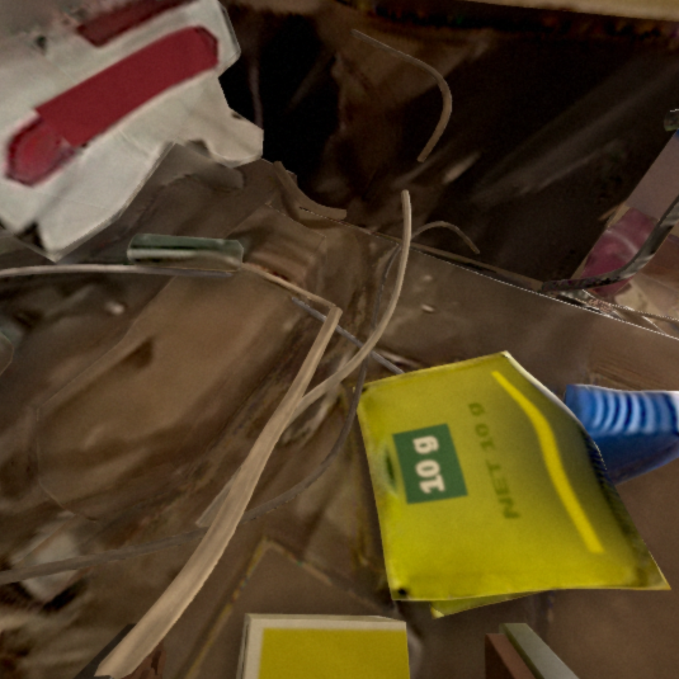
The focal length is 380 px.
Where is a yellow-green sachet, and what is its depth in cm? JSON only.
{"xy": [468, 442], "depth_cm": 9.5}
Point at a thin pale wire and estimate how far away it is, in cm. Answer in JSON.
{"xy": [146, 269], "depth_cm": 11.4}
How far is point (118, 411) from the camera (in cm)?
10.3
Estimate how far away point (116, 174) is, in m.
0.11
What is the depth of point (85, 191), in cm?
10.7
